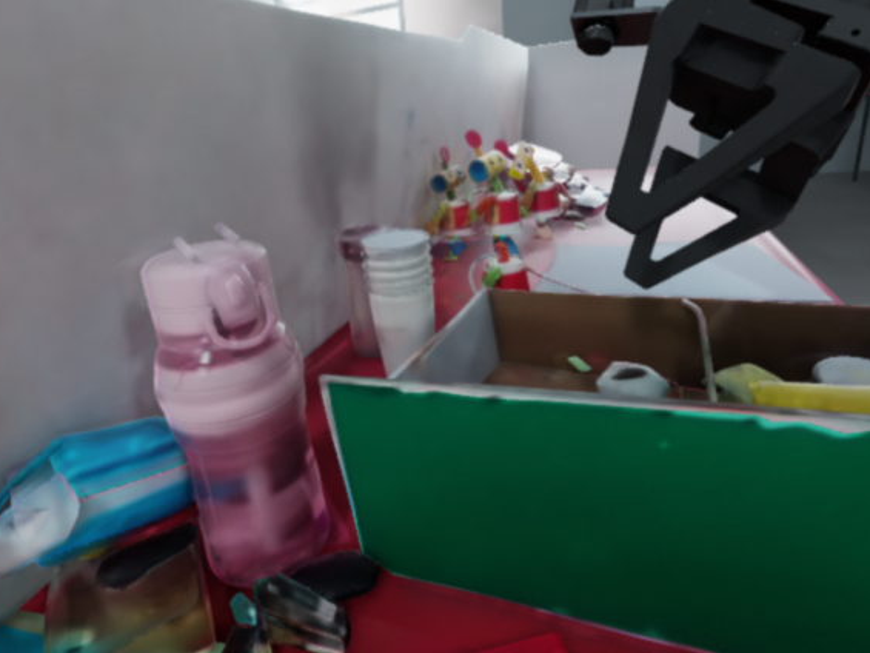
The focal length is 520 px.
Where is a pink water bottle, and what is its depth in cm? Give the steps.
Position in the image: (256, 459)
Edges: (191, 469), (310, 442)
Apparent span = √((310 − 191)² + (469 − 442)²) = 122 px
Physical span ≈ 7.9 cm
Distance = focal length × physical span ÷ apparent span = 520 × 7.9 ÷ 122 = 33.7 cm
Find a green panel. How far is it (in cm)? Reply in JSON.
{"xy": [519, 492], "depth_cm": 29.6}
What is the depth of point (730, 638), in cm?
27.5
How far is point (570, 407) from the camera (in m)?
0.267
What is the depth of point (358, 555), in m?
0.362
